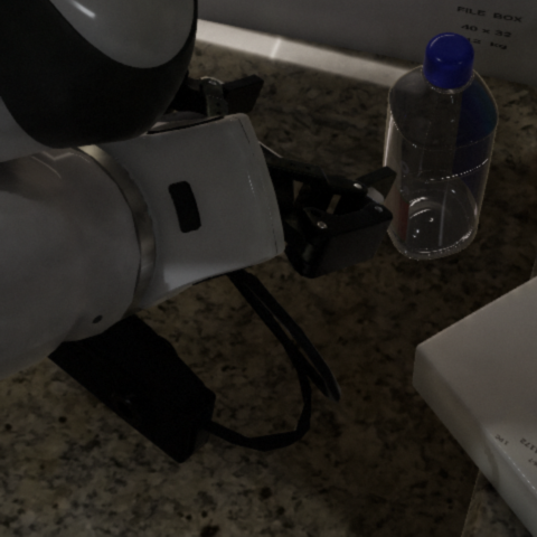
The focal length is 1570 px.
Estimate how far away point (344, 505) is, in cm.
95.7
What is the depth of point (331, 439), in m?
0.98
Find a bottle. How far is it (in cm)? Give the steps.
Pixel: (448, 149)
Endpoints: (383, 159), (488, 168)
Apparent size = sqrt((488 - 383)^2 + (168 - 159)^2) = 105 px
True size: about 6.9 cm
Distance from the camera = focal length * true size / apparent size = 1570 * 6.9 / 105 = 103.2 cm
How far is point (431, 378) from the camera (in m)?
0.84
